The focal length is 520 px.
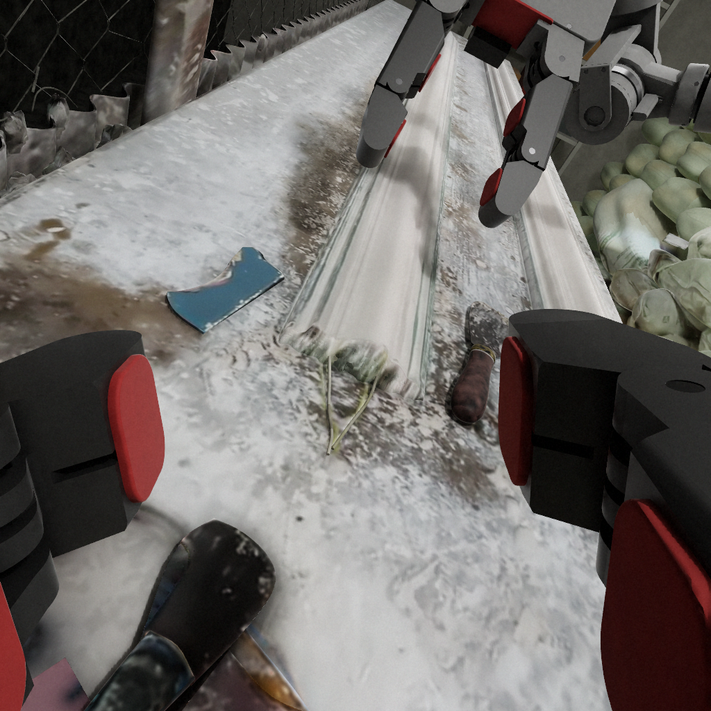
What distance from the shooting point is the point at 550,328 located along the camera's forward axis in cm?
13.4

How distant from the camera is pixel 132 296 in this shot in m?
0.377

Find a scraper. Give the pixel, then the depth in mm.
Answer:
[467,405], 411 mm

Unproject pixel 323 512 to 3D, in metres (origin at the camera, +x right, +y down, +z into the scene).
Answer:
(-0.019, 0.094, 0.310)

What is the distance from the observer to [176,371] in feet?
1.127

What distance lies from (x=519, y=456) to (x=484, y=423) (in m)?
0.319

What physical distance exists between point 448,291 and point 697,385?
0.489 meters

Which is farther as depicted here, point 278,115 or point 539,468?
point 278,115

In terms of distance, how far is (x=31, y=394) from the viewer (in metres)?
0.107

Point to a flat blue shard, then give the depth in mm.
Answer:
(250, 275), 445 mm

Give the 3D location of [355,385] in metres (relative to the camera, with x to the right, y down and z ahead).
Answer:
(0.000, 0.023, 0.402)

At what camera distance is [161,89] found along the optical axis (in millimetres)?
666

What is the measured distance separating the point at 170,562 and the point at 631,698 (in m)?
0.224

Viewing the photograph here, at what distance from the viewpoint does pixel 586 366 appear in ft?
0.348

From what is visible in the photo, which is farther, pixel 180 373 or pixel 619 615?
pixel 180 373

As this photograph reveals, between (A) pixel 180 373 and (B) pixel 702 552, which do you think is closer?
(B) pixel 702 552

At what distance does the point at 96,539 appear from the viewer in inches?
4.73

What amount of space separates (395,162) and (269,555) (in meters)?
0.608

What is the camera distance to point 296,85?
0.896m
